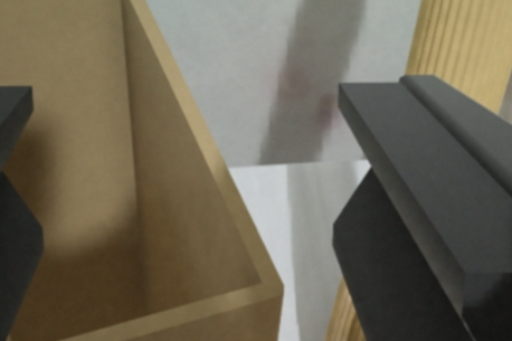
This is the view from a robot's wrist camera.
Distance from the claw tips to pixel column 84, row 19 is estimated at ten centimetres.
